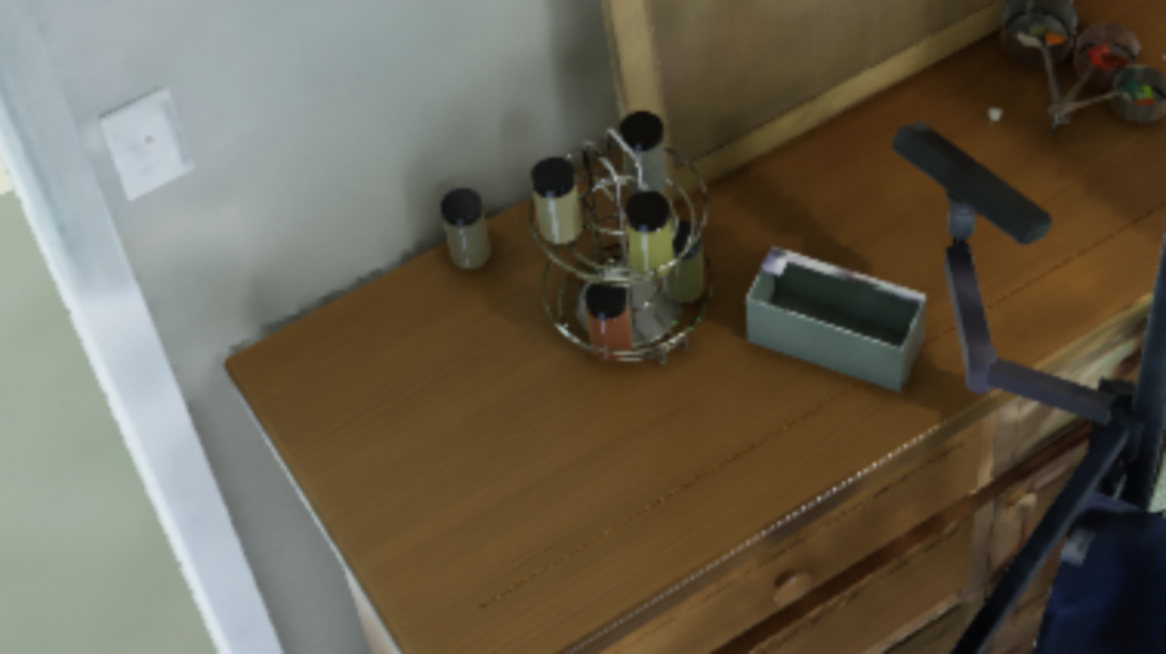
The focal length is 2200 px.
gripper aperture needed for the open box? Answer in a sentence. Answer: Measured across, the open box comes to 0.1 meters.
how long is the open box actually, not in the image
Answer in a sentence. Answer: Tip to tip, the open box measures about 0.2 meters.
